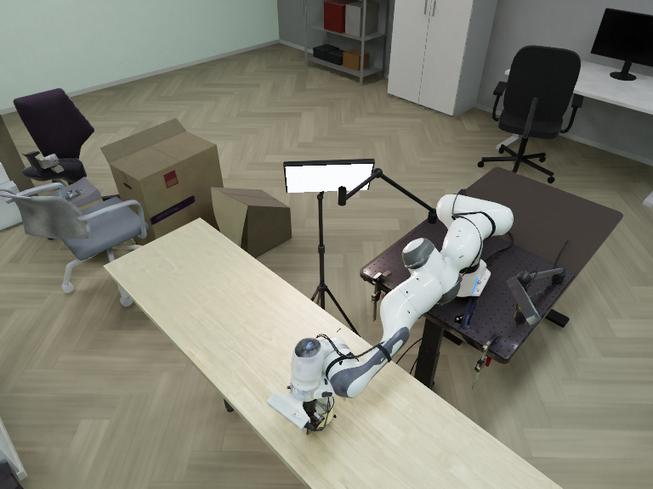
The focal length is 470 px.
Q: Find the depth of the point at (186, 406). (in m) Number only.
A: 2.31
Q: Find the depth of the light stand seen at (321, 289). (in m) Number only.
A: 2.36
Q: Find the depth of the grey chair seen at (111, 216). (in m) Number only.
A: 2.83
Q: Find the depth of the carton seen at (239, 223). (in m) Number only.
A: 2.92
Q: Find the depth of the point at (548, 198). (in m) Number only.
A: 2.38
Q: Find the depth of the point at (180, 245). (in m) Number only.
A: 2.20
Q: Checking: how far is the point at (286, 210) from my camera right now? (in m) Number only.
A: 3.18
